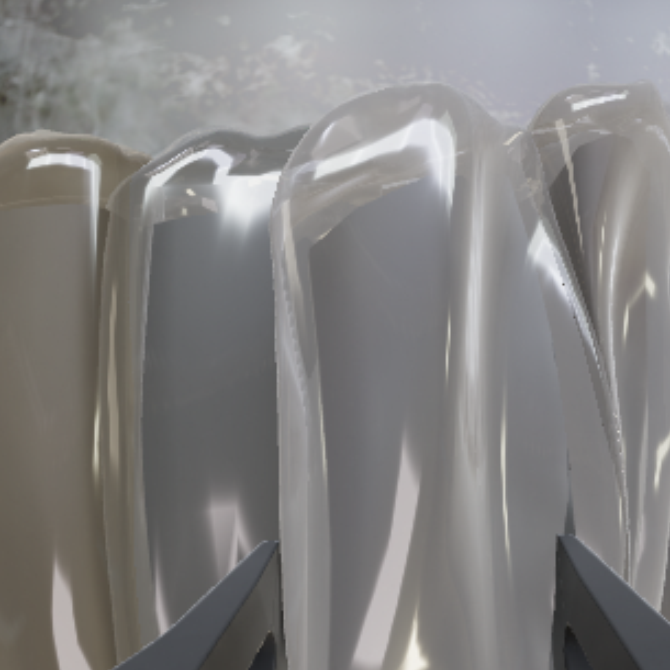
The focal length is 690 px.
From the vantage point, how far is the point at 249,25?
10.72 inches

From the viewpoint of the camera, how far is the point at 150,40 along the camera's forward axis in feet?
0.910

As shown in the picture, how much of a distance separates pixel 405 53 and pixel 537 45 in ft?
0.175

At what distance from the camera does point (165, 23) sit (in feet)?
0.909

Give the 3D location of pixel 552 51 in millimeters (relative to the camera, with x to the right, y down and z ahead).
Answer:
(84, -118, 257)

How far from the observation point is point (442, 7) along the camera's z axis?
263mm

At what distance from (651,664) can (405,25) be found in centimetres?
26.1

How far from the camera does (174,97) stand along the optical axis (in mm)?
275

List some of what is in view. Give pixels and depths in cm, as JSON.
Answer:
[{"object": "packed component", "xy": [383, 537], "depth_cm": 8.1}]

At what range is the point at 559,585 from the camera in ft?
0.313

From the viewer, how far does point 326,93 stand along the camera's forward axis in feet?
0.877

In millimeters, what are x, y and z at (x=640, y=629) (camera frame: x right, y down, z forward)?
(34, 32, 66)

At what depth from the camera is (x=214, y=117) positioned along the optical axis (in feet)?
0.894
